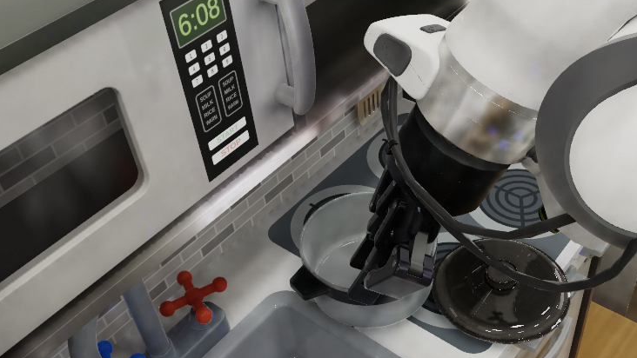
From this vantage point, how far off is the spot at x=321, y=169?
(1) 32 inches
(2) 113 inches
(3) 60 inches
(1) 32 inches

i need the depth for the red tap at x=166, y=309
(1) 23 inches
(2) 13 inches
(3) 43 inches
(1) 23 inches

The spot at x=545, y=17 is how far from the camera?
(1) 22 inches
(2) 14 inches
(2) 14 inches

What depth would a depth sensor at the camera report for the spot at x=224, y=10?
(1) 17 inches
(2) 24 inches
(1) 17 inches

